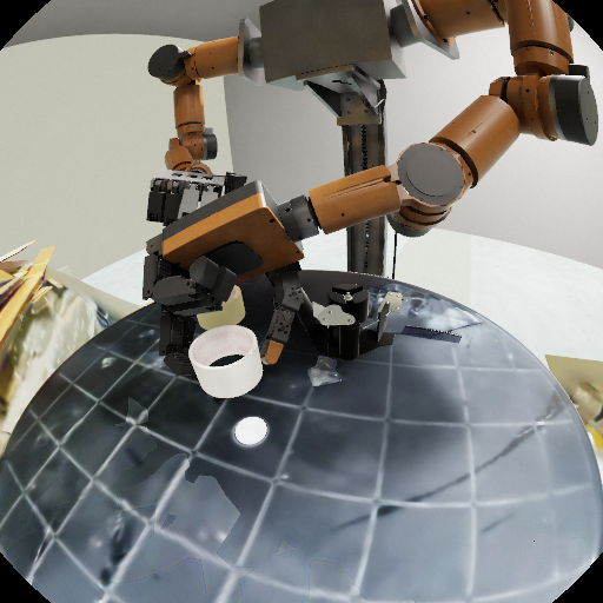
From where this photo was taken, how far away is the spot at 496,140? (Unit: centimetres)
23.6 cm
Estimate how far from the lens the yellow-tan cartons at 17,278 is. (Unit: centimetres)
43.9 cm
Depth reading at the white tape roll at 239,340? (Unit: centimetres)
35.2 cm
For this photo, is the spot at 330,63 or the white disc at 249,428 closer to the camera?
the white disc at 249,428
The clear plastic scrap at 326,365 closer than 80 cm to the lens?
yep
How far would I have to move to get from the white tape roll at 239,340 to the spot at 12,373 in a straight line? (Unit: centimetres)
60.0 cm
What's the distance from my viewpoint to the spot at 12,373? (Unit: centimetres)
34.9 cm
